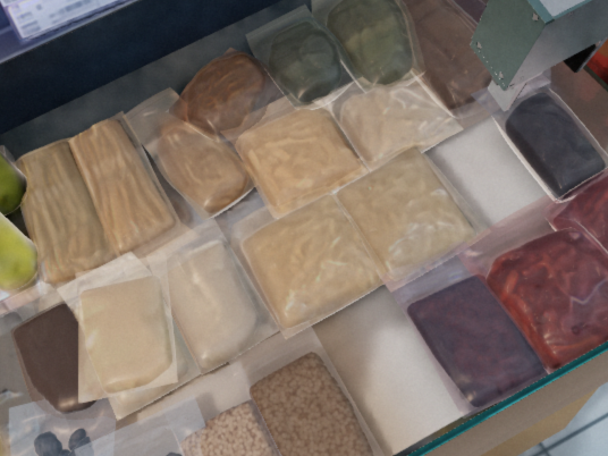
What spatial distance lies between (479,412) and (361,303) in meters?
0.15

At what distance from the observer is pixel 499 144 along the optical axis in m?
0.73

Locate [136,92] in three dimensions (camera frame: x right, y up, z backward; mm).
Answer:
(-214, 174, -846)

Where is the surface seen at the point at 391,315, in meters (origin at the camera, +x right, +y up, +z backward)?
(0.085, -0.085, -0.651)

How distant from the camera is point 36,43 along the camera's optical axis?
0.46 meters

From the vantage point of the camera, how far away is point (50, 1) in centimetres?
45.0

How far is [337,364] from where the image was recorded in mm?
635

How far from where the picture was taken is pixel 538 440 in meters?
1.19

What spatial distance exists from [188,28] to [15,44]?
0.42 meters

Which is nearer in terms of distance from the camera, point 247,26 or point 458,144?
point 458,144

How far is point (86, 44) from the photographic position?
0.80m

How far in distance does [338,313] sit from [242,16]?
0.44 m

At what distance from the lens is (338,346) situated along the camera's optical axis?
64.4 centimetres

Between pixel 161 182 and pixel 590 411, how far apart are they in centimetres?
100.7

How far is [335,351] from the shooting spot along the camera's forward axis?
0.64 metres

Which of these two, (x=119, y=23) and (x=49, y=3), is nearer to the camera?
(x=49, y=3)

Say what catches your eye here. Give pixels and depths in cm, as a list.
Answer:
- tan food pack (313, 144): 71.5 cm
- yellow-green jar (16, 252): 66.2 cm
- off-white food pack (234, 313): 64.2 cm
- dark green food pack (313, 52): 75.9 cm

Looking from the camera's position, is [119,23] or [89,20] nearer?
[89,20]
